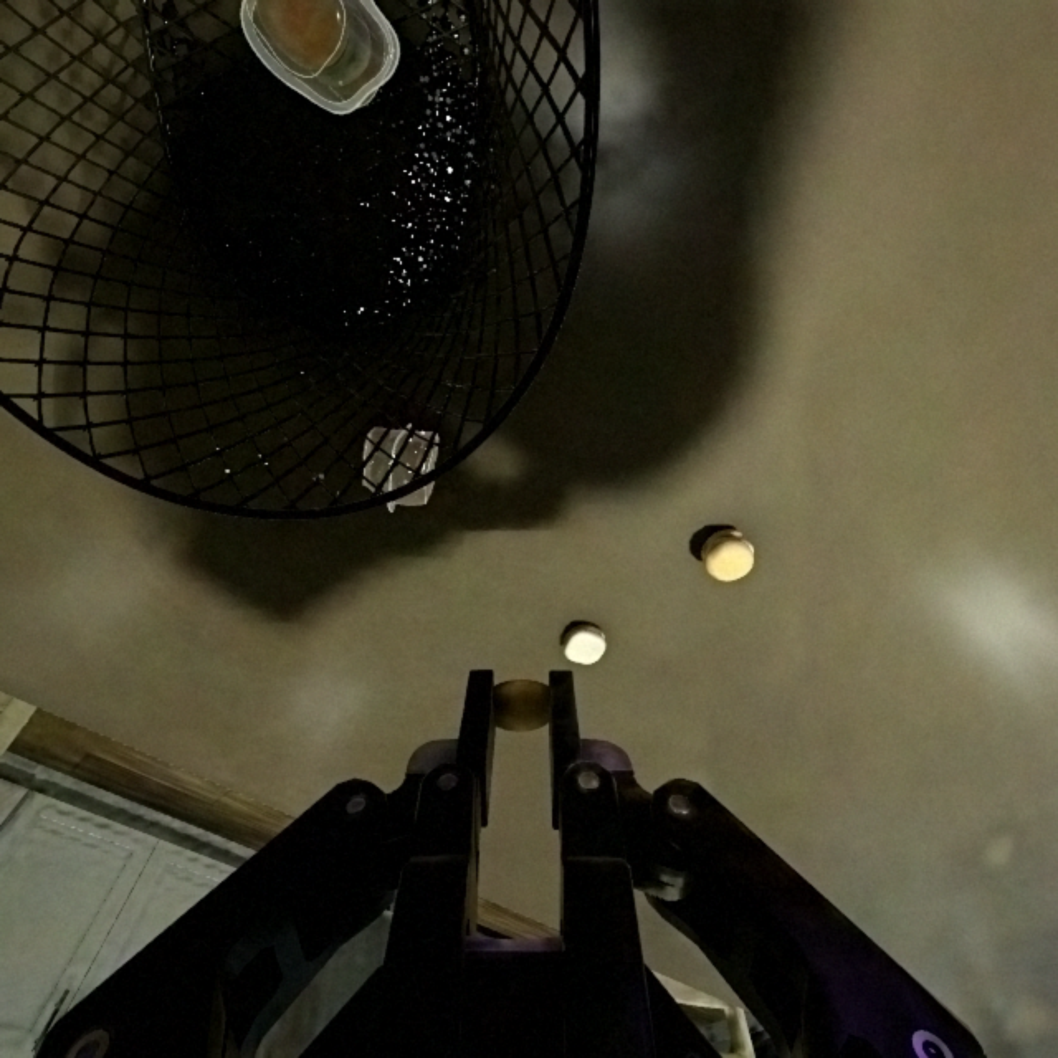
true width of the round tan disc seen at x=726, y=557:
2.3 centimeters.
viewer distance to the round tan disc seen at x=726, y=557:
27.0 centimeters.
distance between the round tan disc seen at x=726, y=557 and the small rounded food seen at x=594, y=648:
9.6 centimeters.
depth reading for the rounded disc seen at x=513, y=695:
15.2 centimeters.
